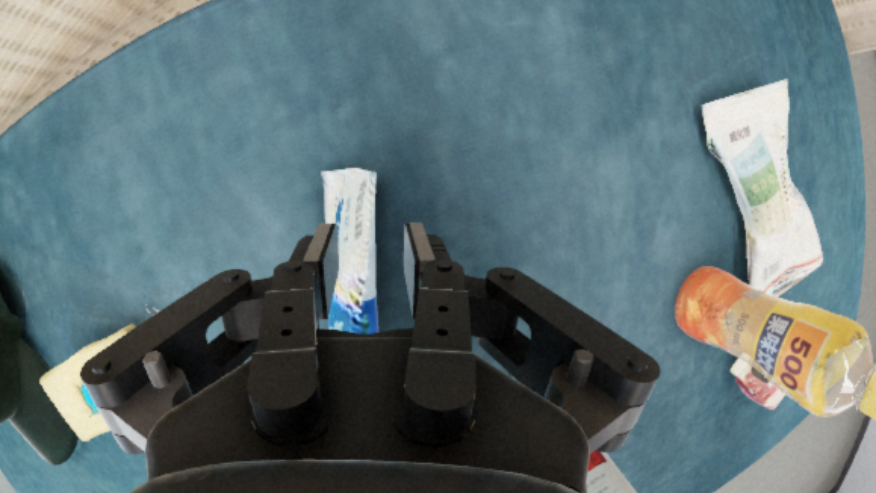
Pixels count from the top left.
Q: pointing at the white snack bag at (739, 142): required horizontal and vertical move
No need to be exact. Spell it out.
A: Thirty-one centimetres to the right / five centimetres up
Q: For a straight-on approach to the spot at (313, 62), what lateral and vertical repositioning does the gripper need first? No need to be exact. Spell it out.
A: Four centimetres to the left / eight centimetres up
Q: For this image, determine the depth of the white snack bag. No need to be exact. Spell it out.
A: Twenty-four centimetres
Q: How far does the spot at (474, 142) sit to either side of the jaws? No need to be exact. Spell it out.
A: Seven centimetres to the right
Q: Along the approach vector, what's the offset from the TCP to the spot at (784, 239)? No need to be exact. Spell it out.
A: Six centimetres
